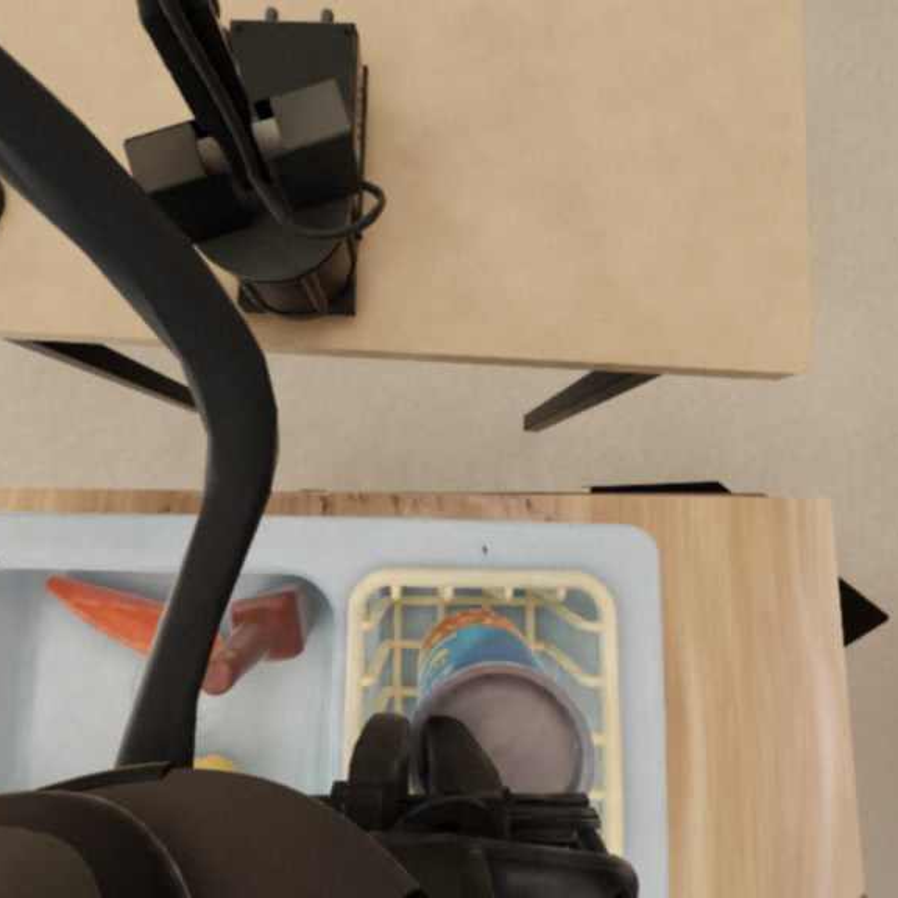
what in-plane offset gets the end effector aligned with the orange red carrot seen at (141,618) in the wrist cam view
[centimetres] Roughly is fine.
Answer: Left: 15 centimetres / up: 3 centimetres.
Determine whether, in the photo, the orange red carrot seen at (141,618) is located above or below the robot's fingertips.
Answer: Above.
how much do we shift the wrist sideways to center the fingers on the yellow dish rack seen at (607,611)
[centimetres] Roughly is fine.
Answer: Right: 9 centimetres.
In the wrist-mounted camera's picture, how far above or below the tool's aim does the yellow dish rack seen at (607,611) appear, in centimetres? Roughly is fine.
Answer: Up: 4 centimetres.
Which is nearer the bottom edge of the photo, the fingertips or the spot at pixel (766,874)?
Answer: The spot at pixel (766,874).
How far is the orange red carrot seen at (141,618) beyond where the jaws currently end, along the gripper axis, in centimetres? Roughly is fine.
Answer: Approx. 9 centimetres.
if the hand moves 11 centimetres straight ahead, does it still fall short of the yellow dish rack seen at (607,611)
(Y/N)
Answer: N.
